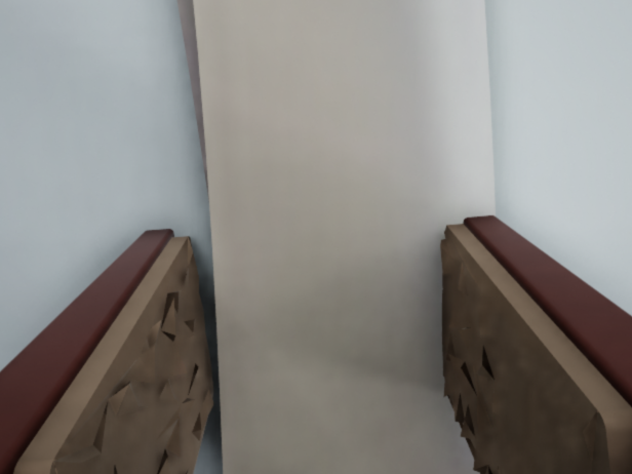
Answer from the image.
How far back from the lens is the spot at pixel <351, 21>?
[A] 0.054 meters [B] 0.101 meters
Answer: A
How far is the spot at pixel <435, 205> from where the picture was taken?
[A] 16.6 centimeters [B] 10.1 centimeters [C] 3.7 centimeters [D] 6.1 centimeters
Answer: D
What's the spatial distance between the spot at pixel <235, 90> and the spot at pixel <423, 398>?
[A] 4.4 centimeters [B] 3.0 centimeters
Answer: A
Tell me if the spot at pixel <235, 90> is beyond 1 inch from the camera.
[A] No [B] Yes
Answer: B
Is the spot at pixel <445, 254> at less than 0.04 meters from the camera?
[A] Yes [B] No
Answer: B
